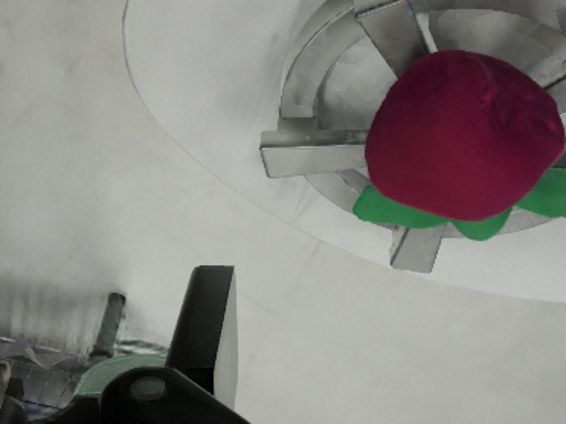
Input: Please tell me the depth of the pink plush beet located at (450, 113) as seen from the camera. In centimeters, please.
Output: 24.7 centimeters.
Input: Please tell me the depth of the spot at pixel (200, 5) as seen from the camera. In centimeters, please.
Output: 31.8 centimeters.
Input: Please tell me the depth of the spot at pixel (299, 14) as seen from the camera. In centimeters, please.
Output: 31.6 centimeters.
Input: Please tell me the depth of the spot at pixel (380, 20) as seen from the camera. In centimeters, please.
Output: 28.1 centimeters.
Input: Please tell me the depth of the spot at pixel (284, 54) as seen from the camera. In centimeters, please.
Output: 33.0 centimeters.
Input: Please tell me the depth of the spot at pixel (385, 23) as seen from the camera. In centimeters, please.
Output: 28.2 centimeters.
